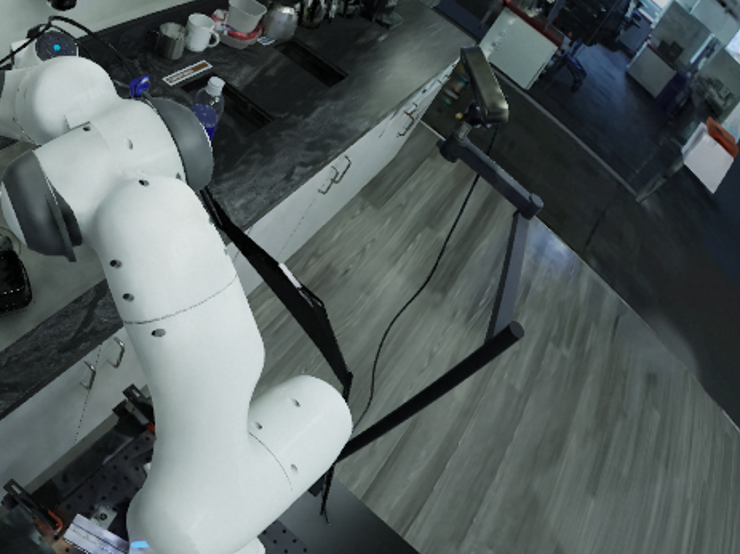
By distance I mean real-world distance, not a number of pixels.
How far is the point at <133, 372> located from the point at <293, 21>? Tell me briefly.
I get 1183 mm.
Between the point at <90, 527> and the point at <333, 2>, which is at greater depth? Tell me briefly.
My answer is the point at <333, 2>.
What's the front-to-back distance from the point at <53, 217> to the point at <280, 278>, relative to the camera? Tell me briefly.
Roughly 212 mm.
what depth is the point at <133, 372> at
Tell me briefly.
I'd say 1387 mm.
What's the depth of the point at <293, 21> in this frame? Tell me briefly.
Its depth is about 1687 mm.
